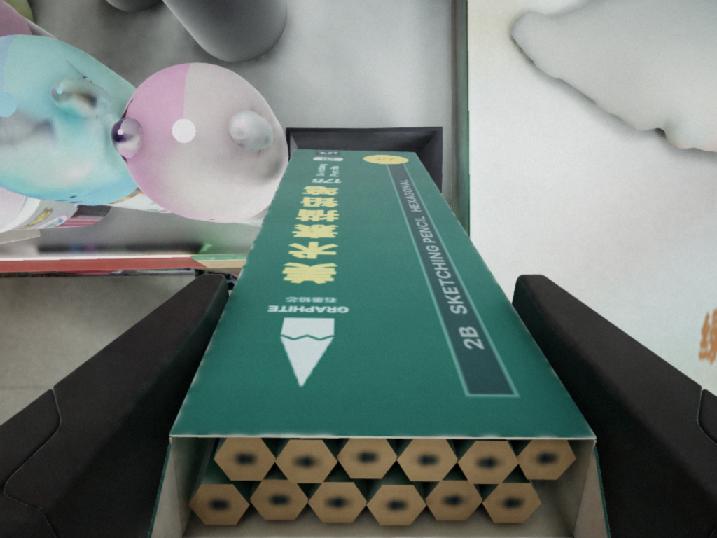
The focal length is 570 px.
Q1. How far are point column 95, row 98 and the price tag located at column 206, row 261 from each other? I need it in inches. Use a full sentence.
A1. Measured in 3D, the distance from point column 95, row 98 to the price tag located at column 206, row 261 is 7.2 inches.

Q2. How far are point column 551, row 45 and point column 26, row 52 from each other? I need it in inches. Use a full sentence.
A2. Measured in 3D, the distance from point column 551, row 45 to point column 26, row 52 is 9.5 inches.

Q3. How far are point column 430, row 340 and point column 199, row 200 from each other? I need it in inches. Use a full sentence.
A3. Measured in 3D, the distance from point column 430, row 340 to point column 199, row 200 is 5.5 inches.

